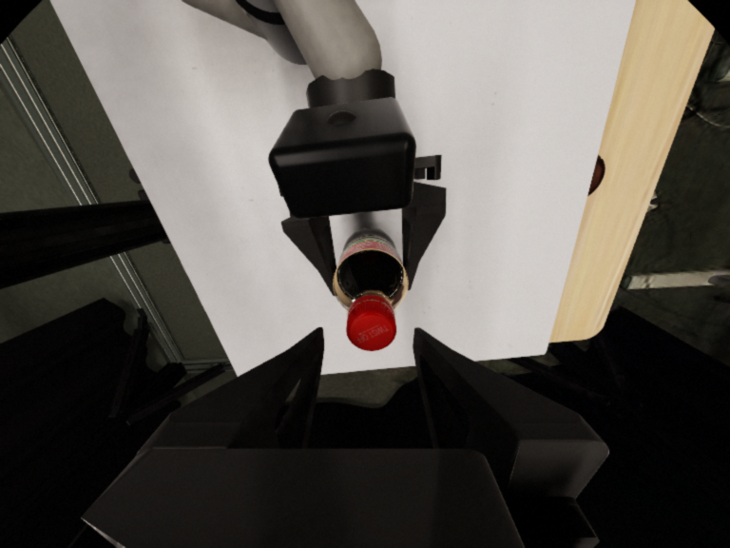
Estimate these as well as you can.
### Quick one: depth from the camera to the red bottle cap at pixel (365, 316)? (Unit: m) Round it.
around 0.12 m

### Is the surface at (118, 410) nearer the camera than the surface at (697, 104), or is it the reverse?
the surface at (697, 104)

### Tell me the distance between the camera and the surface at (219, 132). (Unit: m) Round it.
around 0.23 m

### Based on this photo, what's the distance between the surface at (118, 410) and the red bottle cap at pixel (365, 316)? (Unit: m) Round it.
around 1.48 m

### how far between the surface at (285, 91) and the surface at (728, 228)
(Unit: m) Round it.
around 1.76 m

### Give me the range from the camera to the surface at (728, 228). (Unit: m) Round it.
around 0.92 m

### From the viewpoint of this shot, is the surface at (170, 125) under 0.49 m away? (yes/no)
yes

